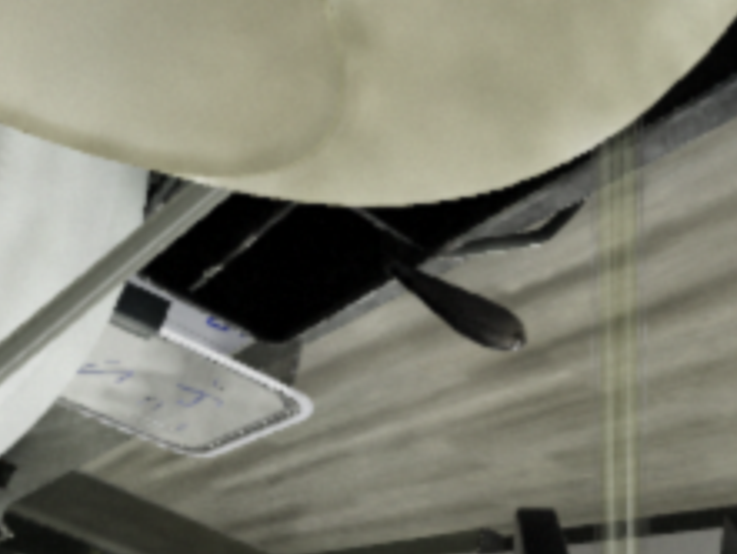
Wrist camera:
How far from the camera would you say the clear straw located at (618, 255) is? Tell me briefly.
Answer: Approximately 7.1 inches.
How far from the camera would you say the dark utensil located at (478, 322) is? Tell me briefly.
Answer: Approximately 8.8 inches.
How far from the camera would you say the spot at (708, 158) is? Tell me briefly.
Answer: Approximately 64.9 inches.
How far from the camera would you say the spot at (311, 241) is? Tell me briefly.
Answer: Approximately 13.5 inches.
